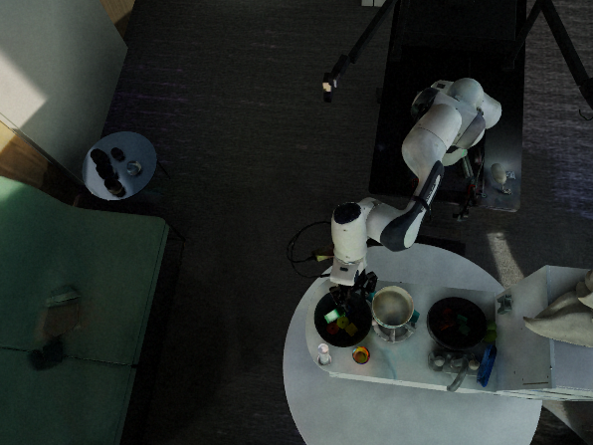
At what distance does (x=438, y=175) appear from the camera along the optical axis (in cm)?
119.5

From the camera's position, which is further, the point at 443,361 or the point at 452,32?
the point at 452,32

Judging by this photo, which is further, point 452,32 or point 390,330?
point 452,32

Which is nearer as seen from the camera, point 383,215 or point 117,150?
point 383,215

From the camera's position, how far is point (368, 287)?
1348 millimetres

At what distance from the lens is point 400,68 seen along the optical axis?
2.150 m

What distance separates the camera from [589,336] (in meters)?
1.051

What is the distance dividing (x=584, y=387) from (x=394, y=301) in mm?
558

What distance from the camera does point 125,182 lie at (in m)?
2.686

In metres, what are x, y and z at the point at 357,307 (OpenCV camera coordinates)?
(0.189, 0.261, 1.458)

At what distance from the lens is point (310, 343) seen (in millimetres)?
1468

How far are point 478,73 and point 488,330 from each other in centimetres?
122.3

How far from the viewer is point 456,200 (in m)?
1.912

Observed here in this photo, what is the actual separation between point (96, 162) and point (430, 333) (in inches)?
83.49

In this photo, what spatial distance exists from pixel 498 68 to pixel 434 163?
119.5 centimetres

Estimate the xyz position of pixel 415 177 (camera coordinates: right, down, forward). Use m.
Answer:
(0.491, -0.184, 1.950)

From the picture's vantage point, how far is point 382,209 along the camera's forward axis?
118.4 centimetres
